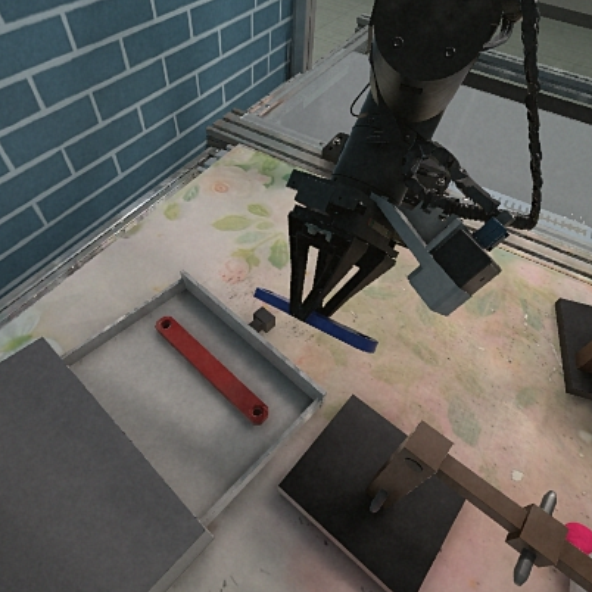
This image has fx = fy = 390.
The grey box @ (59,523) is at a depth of 272 mm.
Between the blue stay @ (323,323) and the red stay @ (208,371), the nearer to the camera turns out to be the blue stay.
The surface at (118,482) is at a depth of 290 mm.
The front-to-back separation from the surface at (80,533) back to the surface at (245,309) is 188 mm.
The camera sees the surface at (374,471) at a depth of 333 mm.
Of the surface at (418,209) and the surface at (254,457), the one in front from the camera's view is the surface at (418,209).
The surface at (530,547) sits 197 mm from the camera.
